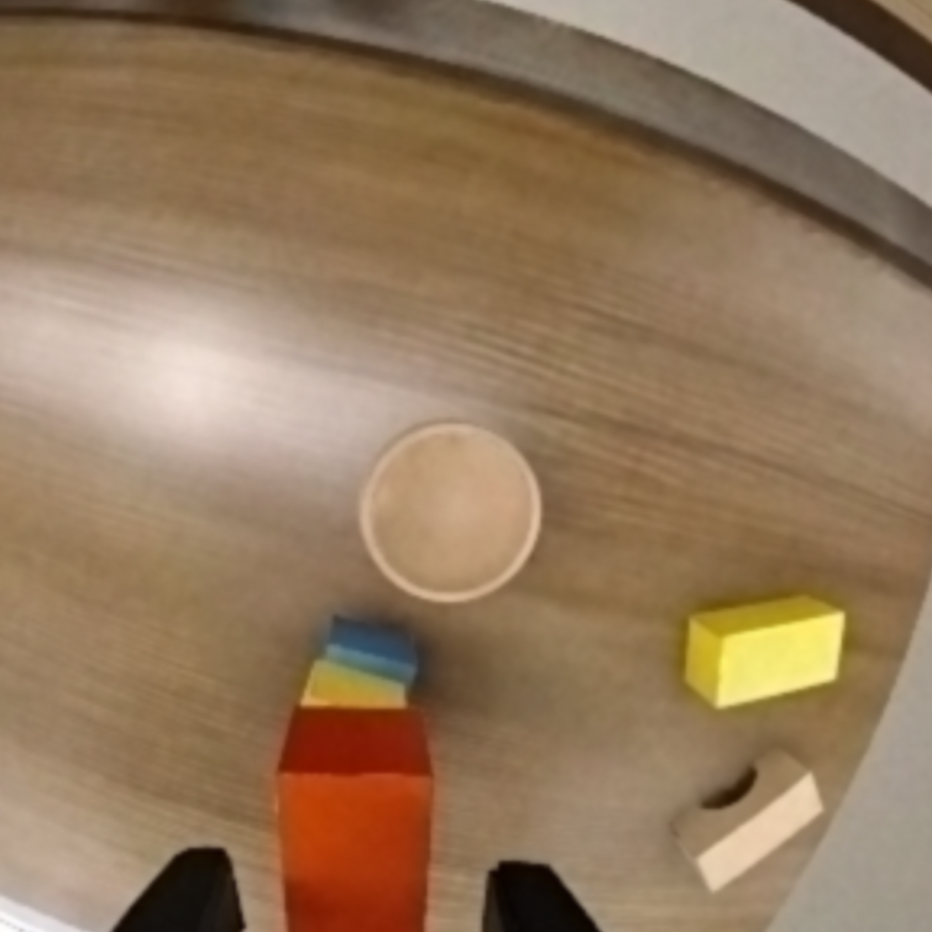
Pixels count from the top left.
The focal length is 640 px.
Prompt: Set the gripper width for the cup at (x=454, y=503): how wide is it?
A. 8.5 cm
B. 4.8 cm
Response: B

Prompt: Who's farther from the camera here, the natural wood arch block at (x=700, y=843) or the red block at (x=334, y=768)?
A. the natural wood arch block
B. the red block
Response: A

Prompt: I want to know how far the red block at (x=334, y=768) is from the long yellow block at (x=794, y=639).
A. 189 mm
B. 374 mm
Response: A

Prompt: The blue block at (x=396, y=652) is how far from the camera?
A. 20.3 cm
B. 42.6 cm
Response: A

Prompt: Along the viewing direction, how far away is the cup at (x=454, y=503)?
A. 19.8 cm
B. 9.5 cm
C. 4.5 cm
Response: A

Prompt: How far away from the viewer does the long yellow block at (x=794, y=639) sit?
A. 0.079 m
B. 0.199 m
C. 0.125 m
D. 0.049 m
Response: B

